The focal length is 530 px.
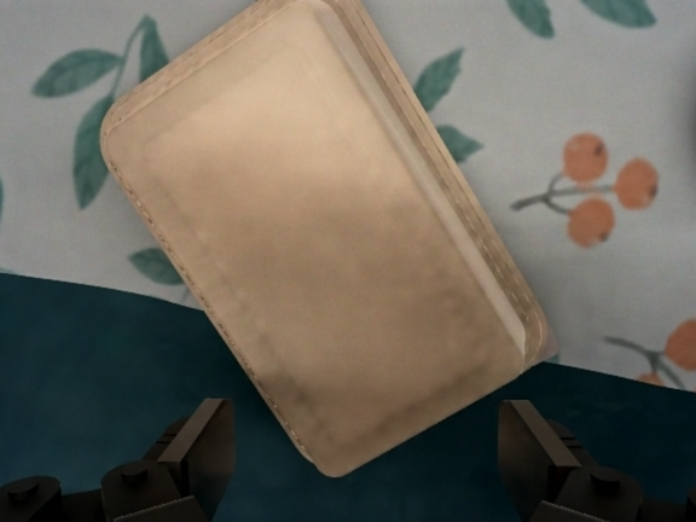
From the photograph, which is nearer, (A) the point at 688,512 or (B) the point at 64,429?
(A) the point at 688,512

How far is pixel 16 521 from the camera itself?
8.7cm

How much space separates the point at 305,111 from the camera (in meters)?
0.165

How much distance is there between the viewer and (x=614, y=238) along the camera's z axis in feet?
0.721

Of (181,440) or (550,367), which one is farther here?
(550,367)

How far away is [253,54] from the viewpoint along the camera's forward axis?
162mm

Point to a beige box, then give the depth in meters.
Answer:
[301, 125], 0.166 meters

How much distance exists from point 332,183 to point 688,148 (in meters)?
0.149

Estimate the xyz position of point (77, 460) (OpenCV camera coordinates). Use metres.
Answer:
(-0.124, 0.092, 0.240)

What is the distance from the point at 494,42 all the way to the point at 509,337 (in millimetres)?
116

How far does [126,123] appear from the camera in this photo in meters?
0.166

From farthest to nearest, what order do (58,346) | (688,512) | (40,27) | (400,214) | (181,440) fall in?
(58,346)
(40,27)
(400,214)
(181,440)
(688,512)

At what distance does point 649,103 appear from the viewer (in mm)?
211

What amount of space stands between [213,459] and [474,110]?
161 mm

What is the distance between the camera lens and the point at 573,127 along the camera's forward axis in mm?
213

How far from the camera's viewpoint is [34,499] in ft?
0.307

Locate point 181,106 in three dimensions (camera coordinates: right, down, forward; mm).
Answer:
(-52, -48, 164)

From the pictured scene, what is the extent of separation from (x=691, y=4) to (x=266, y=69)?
167mm
